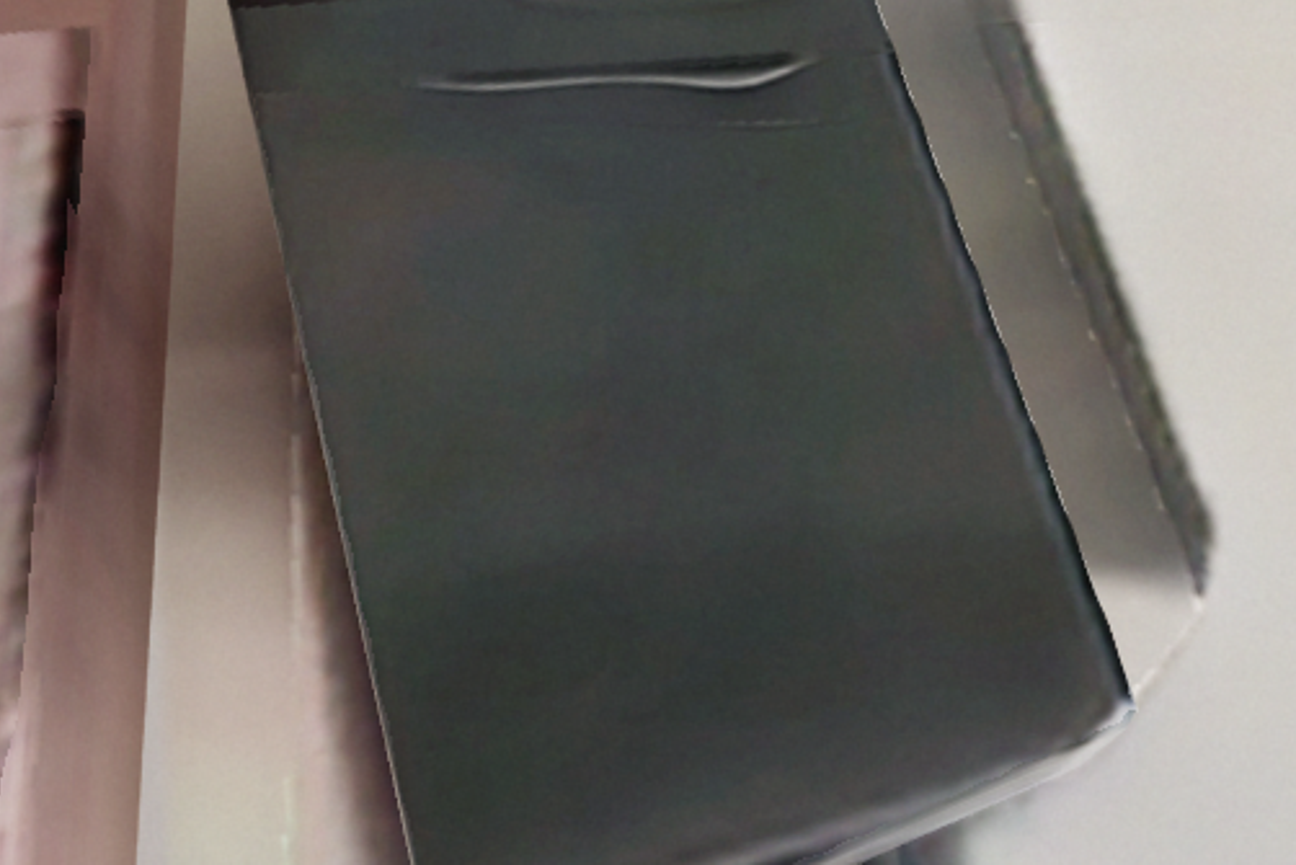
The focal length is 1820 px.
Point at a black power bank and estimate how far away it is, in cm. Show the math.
Position in the image: (558, 83)
Opposite edges: (315, 410), (978, 268)
Size in pixels = √((978 − 315)² + (410 − 268)²) = 678 px
Physical size ≈ 6.7 cm
Distance = focal length × physical size / size in pixels = 1820 × 6.7 / 678 = 18.0 cm
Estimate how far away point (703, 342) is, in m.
0.178
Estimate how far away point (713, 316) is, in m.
0.180
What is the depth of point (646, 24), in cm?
19.4
